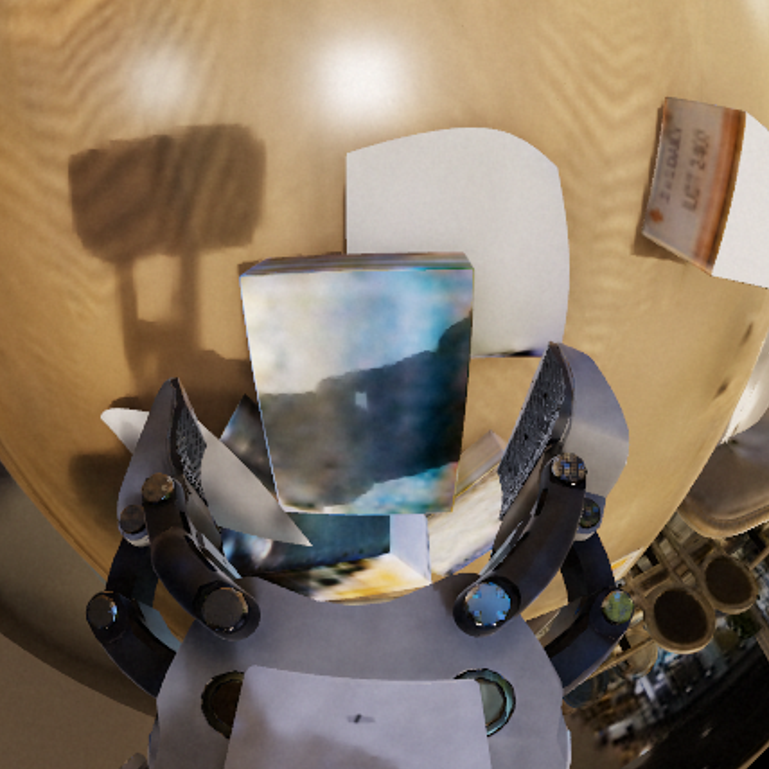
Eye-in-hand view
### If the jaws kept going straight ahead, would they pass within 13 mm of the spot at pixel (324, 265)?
No

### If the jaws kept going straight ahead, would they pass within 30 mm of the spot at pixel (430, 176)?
No

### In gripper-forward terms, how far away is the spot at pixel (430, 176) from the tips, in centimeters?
Around 4.6 cm

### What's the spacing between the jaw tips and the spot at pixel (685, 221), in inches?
Around 6.4 in

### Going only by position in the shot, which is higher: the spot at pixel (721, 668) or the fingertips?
The fingertips

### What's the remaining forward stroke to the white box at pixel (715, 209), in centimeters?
Around 3.1 cm

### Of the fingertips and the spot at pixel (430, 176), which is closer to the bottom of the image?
The fingertips

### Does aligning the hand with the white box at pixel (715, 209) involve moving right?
Yes

